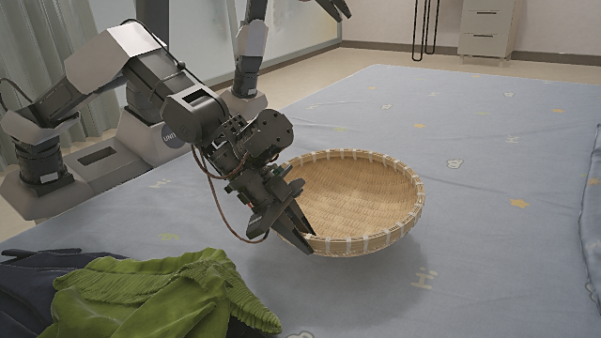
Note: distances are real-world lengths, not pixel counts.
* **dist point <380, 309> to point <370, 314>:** 1.8 centimetres
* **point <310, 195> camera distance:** 77.4 centimetres
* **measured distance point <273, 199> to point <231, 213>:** 29.1 centimetres
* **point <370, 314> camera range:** 55.9 centimetres
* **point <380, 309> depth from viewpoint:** 56.6 centimetres
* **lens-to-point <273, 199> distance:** 54.4 centimetres
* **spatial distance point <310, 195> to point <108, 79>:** 40.7 centimetres
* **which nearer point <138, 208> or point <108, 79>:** Point <108, 79>
